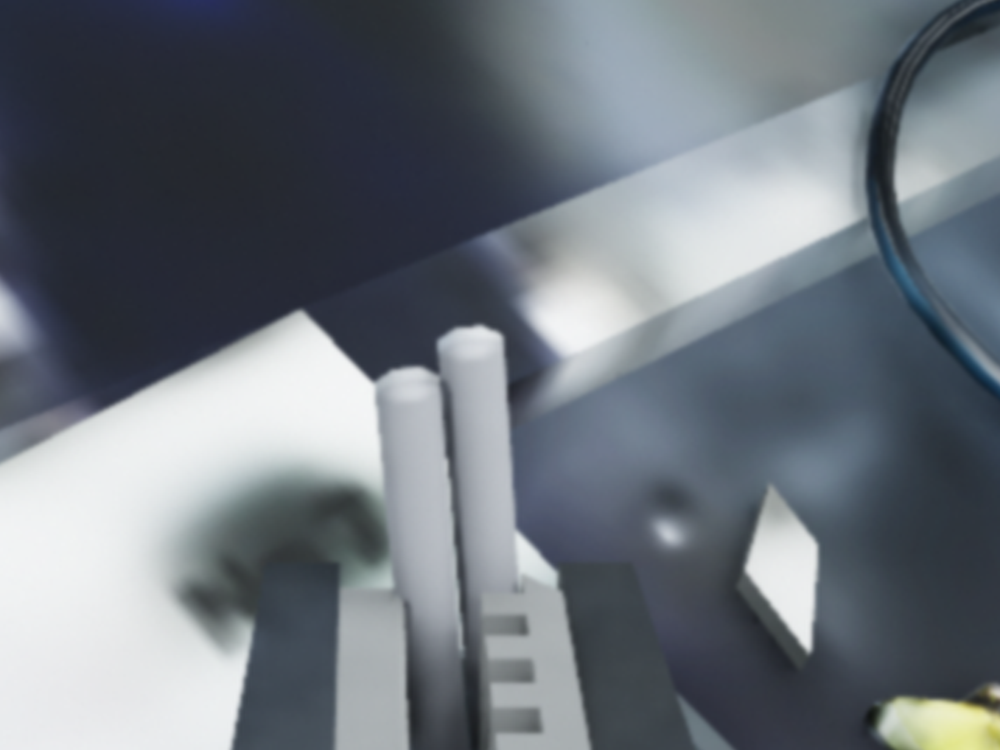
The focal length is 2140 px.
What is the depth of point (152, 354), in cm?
47.2
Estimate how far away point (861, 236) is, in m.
0.560
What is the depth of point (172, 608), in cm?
22.3
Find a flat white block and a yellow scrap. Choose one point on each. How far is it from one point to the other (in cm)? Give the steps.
Flat white block: at (782, 544), depth ≈ 46.3 cm
Yellow scrap: at (987, 731), depth ≈ 43.3 cm
Offset across the image ≈ 4.9 cm
Depth offset = 46.3 - 43.3 = 3.0 cm
Straight-line distance = √(offset across the image² + depth offset²) = √(4.9² + 3.0²) = 5.7 cm
